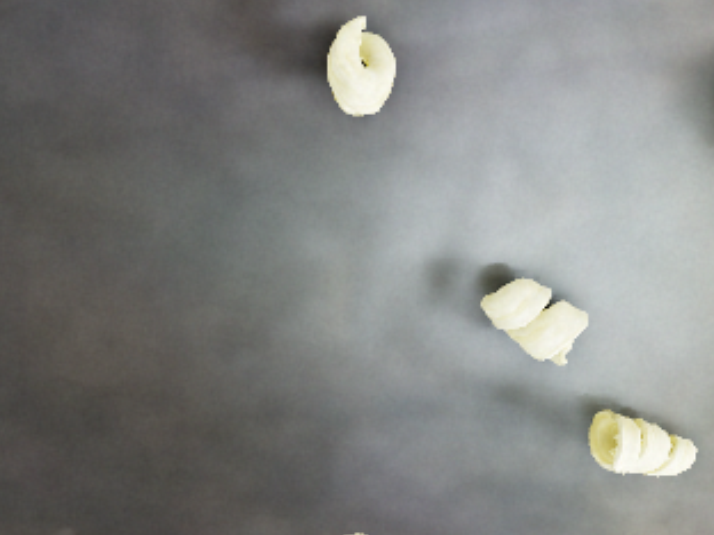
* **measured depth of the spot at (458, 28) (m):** 0.160
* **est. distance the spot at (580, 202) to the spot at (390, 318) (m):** 0.063
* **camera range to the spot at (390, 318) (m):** 0.191
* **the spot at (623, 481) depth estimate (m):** 0.218
